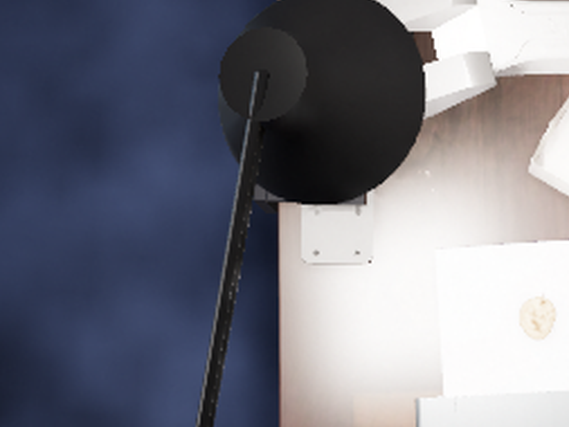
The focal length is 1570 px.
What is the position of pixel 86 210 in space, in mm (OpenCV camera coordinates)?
(-286, -6, 2347)

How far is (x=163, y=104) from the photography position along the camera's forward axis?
235.6 cm

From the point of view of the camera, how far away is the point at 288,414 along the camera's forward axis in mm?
1534

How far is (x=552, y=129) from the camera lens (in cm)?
152.1

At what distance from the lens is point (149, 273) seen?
91.48 inches

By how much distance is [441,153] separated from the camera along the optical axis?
1551 mm

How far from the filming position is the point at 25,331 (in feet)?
7.652

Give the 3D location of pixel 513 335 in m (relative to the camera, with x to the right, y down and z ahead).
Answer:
(0.222, 0.119, 1.517)

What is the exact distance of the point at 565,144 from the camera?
1537 mm

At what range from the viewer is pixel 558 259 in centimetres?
152.1

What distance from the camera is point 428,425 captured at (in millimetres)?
1126

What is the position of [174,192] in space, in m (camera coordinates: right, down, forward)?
(-0.159, -0.032, 2.336)
